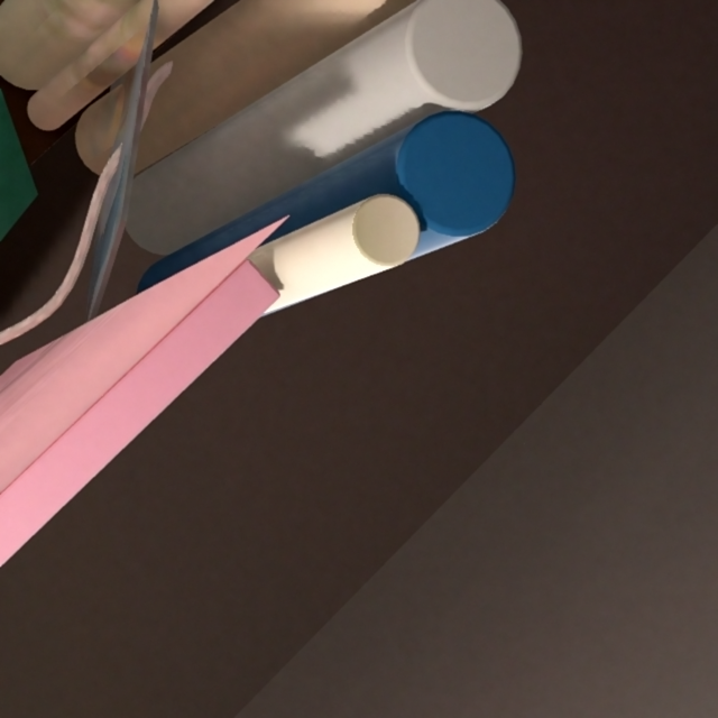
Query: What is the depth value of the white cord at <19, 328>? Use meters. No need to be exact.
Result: about 1.7 meters
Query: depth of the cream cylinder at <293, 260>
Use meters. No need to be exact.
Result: about 1.4 meters
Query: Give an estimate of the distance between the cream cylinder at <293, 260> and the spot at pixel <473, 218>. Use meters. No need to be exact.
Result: about 0.1 meters
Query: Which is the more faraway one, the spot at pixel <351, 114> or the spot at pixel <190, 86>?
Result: the spot at pixel <190, 86>
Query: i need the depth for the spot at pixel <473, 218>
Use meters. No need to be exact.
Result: about 1.3 meters
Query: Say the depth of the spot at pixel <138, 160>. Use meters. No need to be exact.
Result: about 1.7 meters
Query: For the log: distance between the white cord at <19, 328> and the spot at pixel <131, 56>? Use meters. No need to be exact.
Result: about 0.2 meters
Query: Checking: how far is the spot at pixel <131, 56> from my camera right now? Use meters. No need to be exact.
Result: about 1.6 meters
